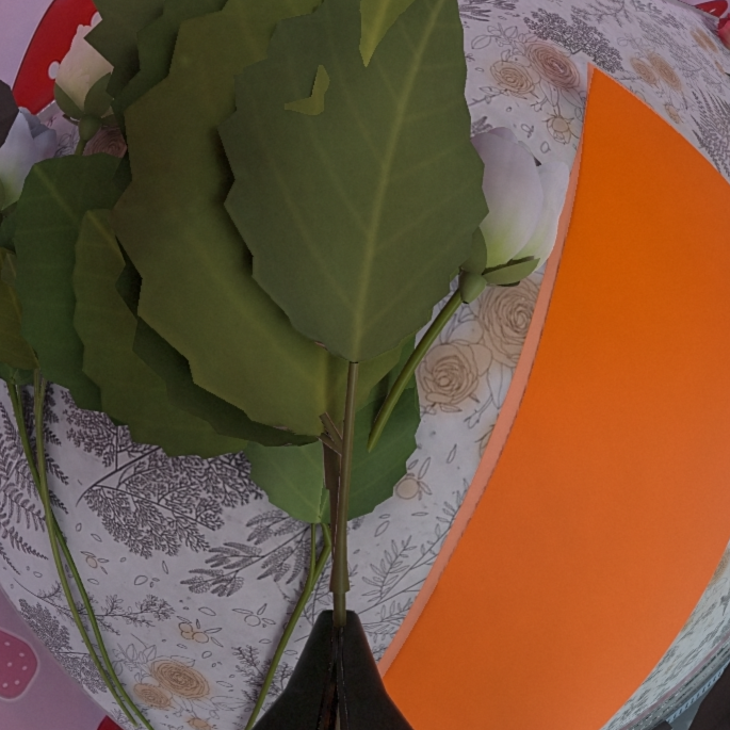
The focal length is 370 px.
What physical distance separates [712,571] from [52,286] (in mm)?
461

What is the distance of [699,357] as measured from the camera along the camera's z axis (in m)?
0.17

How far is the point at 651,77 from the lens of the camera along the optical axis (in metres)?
0.16

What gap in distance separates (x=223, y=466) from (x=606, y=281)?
0.20 metres

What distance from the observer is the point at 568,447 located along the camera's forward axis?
15.8 centimetres

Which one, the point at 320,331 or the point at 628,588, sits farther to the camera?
the point at 628,588

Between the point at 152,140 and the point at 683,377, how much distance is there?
0.26m

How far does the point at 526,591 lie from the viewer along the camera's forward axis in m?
0.16

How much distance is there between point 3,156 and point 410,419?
22.5 centimetres

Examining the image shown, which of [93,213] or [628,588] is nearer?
[93,213]

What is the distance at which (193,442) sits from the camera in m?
0.11

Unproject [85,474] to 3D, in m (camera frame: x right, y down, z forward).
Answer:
(-0.138, 0.054, 0.141)

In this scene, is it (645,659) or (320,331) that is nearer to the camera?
(320,331)

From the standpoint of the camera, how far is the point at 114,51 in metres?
0.03

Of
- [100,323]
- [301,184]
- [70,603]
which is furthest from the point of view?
[70,603]

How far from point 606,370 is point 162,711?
0.35 meters

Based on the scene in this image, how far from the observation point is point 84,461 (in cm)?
14.0

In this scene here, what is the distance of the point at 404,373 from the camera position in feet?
0.45

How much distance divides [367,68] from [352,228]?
0.03 meters

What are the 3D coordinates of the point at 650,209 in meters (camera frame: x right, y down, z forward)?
(0.169, -0.093, 0.160)

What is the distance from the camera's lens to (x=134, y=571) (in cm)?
14.4

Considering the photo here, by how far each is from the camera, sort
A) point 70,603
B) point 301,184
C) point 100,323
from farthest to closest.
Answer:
point 70,603
point 100,323
point 301,184

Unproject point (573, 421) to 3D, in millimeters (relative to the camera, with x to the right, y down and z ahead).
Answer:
(101, 27, 158)
